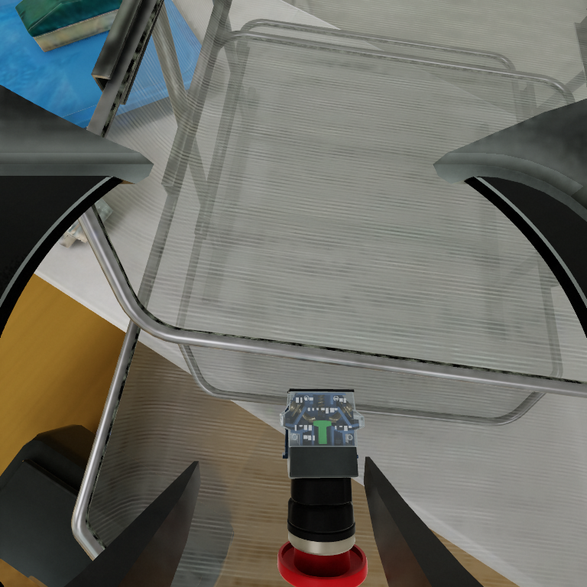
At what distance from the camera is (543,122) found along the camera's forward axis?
0.012m

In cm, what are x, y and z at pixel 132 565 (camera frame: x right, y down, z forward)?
(-3.6, 6.1, 6.2)

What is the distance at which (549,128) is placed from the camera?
0.013m

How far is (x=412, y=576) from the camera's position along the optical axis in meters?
0.065

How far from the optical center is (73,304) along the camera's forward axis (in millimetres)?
952

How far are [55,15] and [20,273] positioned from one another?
1.596 ft

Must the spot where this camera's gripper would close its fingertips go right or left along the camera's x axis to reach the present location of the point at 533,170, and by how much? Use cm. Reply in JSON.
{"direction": "right", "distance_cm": 1.7}

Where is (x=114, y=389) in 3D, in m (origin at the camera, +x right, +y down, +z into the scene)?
(-0.081, 0.043, 0.124)

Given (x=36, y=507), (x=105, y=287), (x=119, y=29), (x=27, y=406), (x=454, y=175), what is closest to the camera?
(x=454, y=175)

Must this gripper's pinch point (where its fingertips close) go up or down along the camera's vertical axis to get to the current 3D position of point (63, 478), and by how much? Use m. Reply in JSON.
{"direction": "down", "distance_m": 0.341}

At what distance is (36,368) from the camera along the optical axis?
89.2cm

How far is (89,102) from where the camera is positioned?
1.012 ft

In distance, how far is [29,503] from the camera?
0.579 metres

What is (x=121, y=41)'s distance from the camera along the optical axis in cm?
9.5

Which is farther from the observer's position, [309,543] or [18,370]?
[18,370]

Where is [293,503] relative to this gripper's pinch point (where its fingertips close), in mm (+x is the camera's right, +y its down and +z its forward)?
(4, 28, 25)

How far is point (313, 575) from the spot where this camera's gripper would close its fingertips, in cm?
5.0

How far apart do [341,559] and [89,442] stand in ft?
2.799

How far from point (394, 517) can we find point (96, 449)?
119 mm

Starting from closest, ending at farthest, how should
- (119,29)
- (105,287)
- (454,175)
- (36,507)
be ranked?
(454,175), (119,29), (105,287), (36,507)

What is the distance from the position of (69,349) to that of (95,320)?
0.116m

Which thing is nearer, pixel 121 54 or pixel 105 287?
pixel 121 54

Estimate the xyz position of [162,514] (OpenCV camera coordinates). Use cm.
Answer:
(-3.5, 6.0, 7.5)

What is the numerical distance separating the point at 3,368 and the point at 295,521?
47.88 inches

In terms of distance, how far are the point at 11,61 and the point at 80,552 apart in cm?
83.9

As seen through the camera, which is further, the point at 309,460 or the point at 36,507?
the point at 36,507

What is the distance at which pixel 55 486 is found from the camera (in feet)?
1.933
